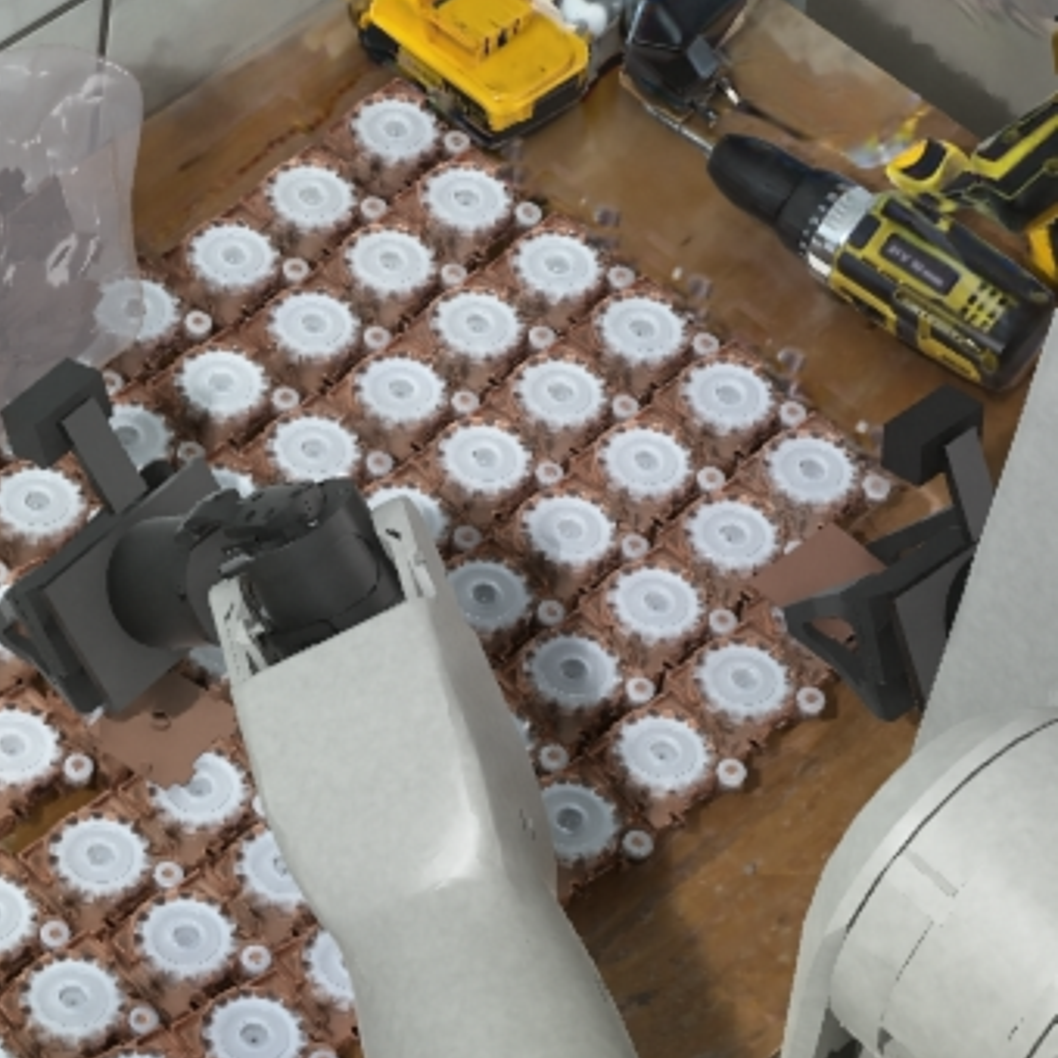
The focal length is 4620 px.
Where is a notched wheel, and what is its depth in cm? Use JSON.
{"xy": [655, 763], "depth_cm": 210.6}
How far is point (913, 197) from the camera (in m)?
2.310
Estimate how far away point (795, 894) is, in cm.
209.8
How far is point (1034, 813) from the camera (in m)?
1.361
